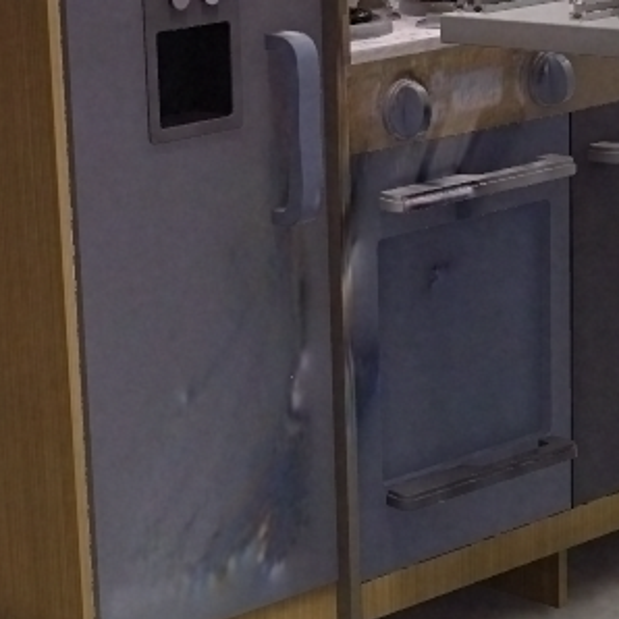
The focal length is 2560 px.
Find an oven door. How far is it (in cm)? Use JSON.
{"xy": [420, 289], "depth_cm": 239.0}
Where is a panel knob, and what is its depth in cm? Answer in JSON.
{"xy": [410, 113], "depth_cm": 230.1}
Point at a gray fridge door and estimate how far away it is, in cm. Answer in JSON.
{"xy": [254, 528], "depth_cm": 230.5}
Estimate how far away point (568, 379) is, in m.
2.532
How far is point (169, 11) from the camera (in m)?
2.131
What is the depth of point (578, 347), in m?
2.533
